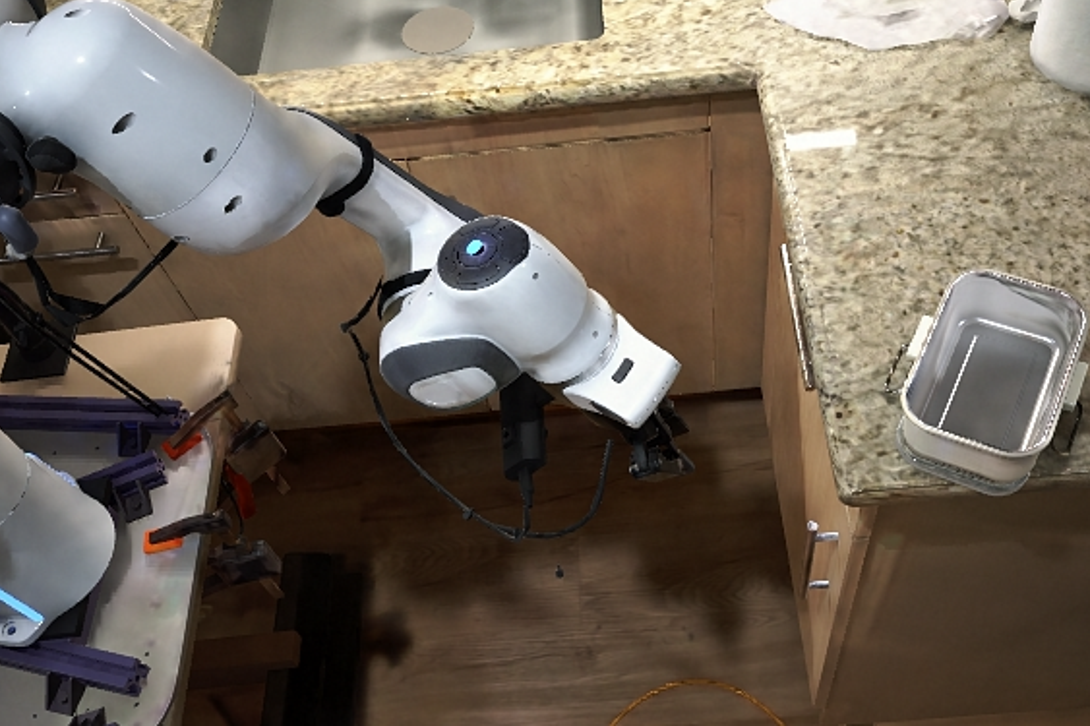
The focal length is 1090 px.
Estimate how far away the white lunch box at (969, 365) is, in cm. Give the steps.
Real span ≈ 14.5 cm
Edge pixels: (910, 345), (1076, 401)
Span in the image = √((1076 − 910)² + (401 − 345)²) = 175 px
Distance = focal length × real span / span in the image = 1090 × 14.5 / 175 = 90.3 cm
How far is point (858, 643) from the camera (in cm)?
139.3
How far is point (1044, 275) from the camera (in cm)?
109.4
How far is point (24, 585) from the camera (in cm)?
101.7
